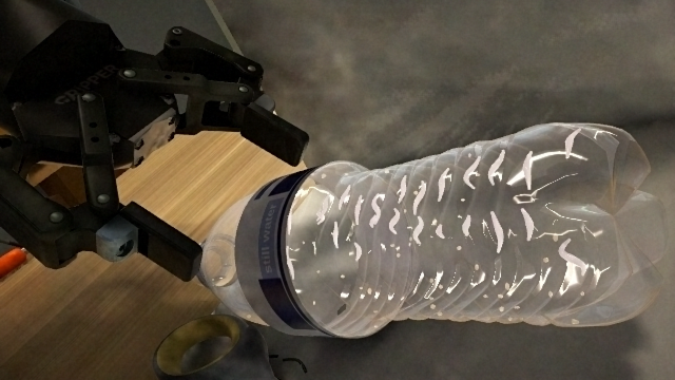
the spot at (527,80) depth value: 26cm
the scissors seen at (243,357) observed depth: 22cm
the spot at (134,249) distance to camera: 22cm
camera-to-spot at (401,190) distance: 16cm
closer one (the spot at (422,87), the clear plastic water bottle seen at (488,245)): the clear plastic water bottle seen at (488,245)
distance between the spot at (401,190) and the clear plastic water bottle seen at (488,245): 3cm
depth at the spot at (563,88): 26cm
